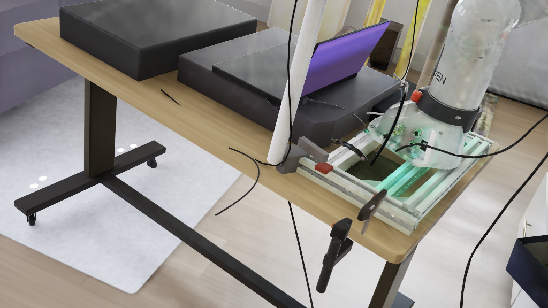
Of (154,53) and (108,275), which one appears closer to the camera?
(154,53)

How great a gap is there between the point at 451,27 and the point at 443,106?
0.182 m

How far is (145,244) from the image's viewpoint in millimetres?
1960

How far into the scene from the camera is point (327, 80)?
136.2 cm

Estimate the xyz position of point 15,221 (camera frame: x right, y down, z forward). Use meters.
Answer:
(-0.900, 0.234, 1.939)

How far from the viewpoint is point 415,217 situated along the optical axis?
3.515 feet

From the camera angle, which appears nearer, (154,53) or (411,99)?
(411,99)

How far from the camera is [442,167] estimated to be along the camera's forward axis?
1216 mm

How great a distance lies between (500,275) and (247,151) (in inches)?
56.19

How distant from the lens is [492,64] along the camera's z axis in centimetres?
109.3

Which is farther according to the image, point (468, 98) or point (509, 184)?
point (509, 184)

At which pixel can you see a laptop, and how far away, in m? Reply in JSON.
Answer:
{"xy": [357, 47], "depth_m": 1.353}

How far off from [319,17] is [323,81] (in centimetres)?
36.0

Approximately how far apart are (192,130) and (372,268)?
110.1 centimetres

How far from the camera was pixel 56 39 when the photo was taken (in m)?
1.533

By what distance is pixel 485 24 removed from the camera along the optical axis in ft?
3.247

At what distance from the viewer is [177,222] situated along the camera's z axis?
1.931 meters

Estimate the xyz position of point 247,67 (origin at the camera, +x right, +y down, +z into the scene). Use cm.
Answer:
(-6.6, -21.6, 139.0)
